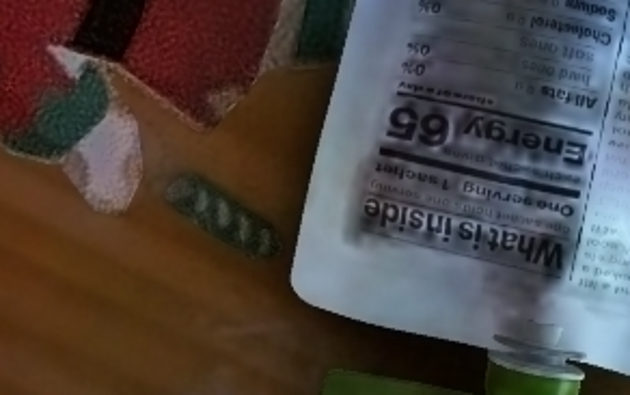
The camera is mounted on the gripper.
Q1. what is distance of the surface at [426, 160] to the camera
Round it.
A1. 17 cm, roughly.

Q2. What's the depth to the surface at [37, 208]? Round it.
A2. Its depth is about 19 cm.

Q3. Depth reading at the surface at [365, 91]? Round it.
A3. 18 cm, roughly.

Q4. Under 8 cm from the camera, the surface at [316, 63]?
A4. no

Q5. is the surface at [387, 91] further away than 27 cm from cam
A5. no

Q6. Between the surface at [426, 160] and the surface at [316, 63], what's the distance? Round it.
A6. Somewhere around 3 cm.

